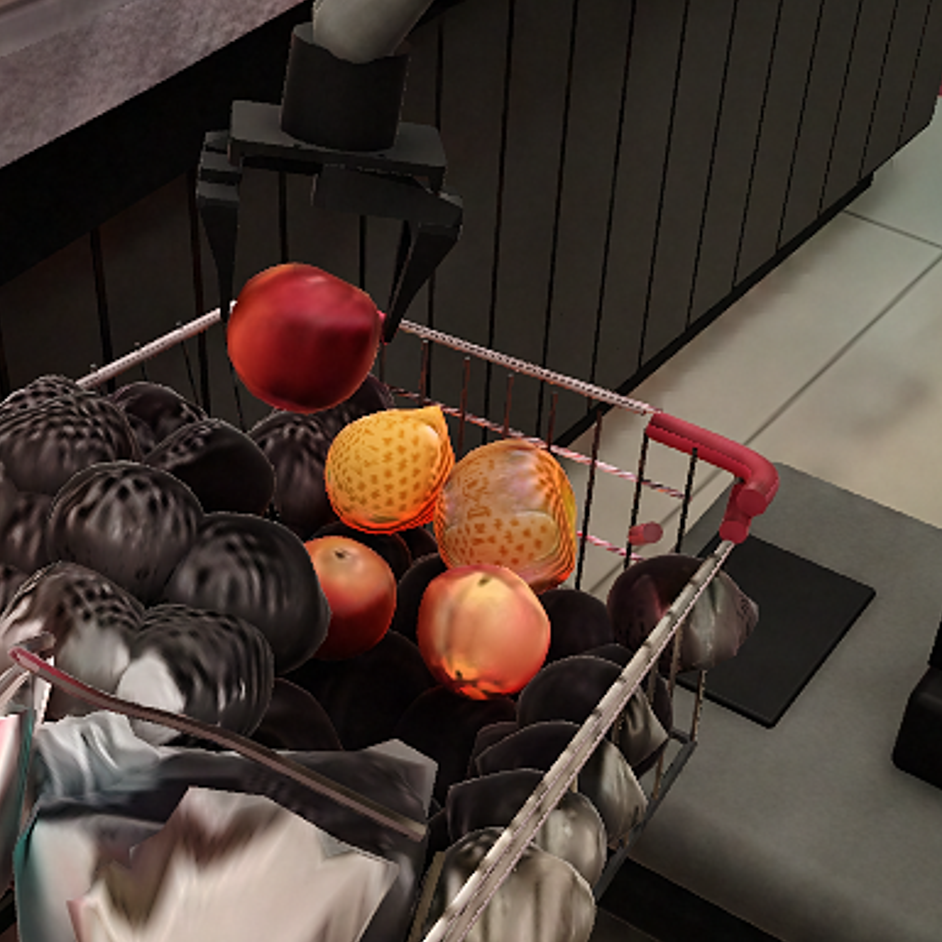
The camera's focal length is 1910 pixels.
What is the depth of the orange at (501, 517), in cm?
113.5
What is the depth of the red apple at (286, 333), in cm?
94.9
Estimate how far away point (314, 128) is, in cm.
88.7
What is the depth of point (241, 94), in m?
1.232
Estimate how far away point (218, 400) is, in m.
1.489
